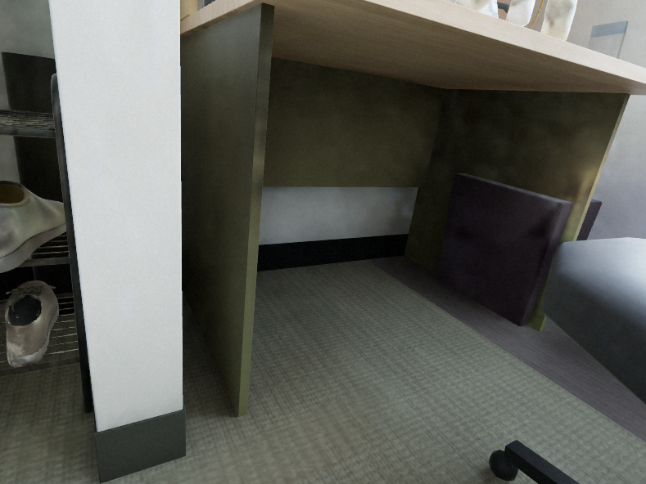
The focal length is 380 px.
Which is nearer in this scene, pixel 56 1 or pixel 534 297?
pixel 56 1

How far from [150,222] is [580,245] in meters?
0.57

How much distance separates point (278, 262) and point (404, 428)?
824 millimetres

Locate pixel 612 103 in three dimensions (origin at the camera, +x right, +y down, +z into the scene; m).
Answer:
(0.794, -0.381, 1.063)

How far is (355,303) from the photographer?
1.31m

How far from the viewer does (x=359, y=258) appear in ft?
5.54

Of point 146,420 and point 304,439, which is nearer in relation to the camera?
point 146,420

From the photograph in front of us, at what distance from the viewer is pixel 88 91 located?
423 millimetres

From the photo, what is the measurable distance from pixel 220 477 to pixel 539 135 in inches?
50.94

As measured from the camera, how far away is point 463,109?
58.12 inches

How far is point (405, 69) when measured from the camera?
3.516 feet

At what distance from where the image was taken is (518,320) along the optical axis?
4.254 feet

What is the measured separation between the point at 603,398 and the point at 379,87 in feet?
3.83

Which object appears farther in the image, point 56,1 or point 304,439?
point 304,439

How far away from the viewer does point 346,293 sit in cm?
137.4

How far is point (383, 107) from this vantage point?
4.680 feet

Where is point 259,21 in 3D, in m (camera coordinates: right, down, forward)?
(-0.091, -0.314, 0.539)
